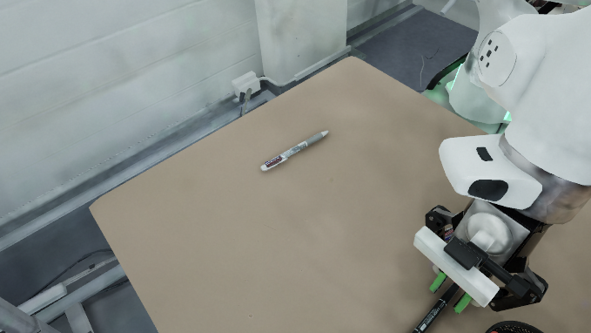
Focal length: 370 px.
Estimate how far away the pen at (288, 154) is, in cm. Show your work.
Actual size ~ 13.9 cm
Endpoints: (261, 169), (327, 133)
Size in pixels = sqrt((327 - 261)**2 + (169 - 133)**2) = 75 px
Distance from the camera = focal length * actual size / size in pixels = 370 * 13.9 / 75 = 68.6 cm
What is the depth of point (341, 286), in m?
0.492
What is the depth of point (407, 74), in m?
2.251
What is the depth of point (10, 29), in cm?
124.2
